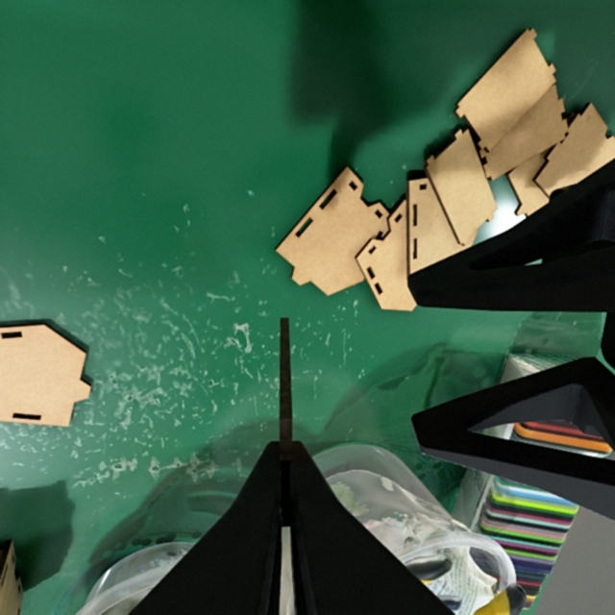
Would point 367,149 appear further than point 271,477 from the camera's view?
Yes

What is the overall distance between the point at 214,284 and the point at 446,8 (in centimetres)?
17.6

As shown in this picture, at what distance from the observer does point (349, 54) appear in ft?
0.667

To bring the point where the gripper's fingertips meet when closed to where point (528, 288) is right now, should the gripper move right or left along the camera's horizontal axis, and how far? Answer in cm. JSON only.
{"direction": "right", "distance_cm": 5.4}

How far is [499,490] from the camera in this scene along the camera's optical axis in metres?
0.302

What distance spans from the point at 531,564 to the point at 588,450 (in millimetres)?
103

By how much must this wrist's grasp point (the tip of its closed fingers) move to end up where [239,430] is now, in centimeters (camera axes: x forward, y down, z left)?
(14.6, 3.3, 3.4)

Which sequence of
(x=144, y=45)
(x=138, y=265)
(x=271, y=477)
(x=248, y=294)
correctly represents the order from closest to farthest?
(x=271, y=477) → (x=144, y=45) → (x=138, y=265) → (x=248, y=294)

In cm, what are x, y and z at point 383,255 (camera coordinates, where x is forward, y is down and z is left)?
(24.2, -2.9, -4.2)

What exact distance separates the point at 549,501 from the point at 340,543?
12.15 inches

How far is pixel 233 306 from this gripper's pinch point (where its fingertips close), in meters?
0.127

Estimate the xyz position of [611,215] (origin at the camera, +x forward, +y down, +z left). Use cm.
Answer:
(12.1, -2.5, -8.4)

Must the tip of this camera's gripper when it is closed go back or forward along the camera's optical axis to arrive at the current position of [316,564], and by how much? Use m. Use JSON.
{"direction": "back", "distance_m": 0.053}

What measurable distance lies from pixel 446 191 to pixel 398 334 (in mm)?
90

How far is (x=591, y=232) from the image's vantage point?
123 millimetres

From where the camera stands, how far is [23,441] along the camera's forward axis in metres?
0.215

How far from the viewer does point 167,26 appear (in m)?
0.175

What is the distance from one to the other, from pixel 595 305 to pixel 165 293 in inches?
6.99

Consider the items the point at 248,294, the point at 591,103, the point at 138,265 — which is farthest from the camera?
the point at 591,103

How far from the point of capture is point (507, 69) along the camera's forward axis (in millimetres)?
230

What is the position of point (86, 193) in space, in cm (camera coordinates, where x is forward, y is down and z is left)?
(18.6, -4.9, 9.4)

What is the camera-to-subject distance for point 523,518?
0.309 m

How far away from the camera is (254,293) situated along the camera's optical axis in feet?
0.753

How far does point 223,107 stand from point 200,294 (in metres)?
0.088

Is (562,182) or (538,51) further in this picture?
(562,182)

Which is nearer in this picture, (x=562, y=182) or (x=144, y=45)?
(x=144, y=45)

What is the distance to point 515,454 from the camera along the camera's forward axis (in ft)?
0.394
